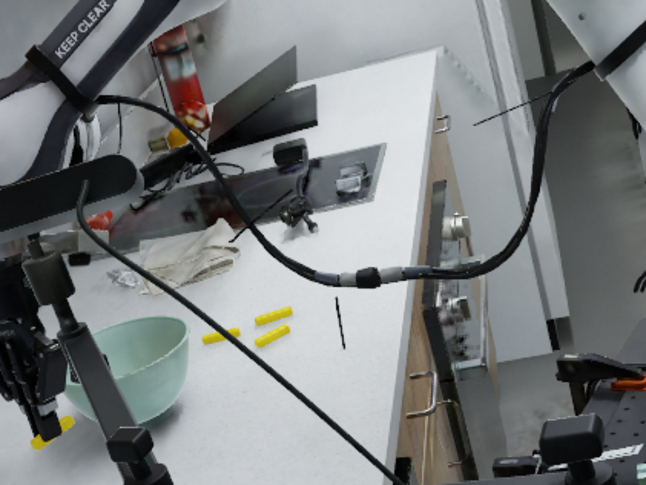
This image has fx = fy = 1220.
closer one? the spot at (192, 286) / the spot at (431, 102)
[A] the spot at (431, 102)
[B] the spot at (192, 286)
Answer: [B] the spot at (192, 286)
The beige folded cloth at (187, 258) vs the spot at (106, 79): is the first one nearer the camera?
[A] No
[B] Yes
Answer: [A] No
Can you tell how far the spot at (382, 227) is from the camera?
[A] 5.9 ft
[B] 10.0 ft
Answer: [A] 5.9 ft
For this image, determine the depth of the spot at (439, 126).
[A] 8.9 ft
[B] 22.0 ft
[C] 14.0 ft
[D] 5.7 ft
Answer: [A] 8.9 ft
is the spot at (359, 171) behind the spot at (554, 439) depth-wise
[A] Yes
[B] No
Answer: [A] Yes
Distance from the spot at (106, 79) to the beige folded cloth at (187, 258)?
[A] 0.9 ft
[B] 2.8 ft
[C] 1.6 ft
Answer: [B] 2.8 ft
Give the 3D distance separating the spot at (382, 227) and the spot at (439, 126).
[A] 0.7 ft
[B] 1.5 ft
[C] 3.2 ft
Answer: [C] 3.2 ft
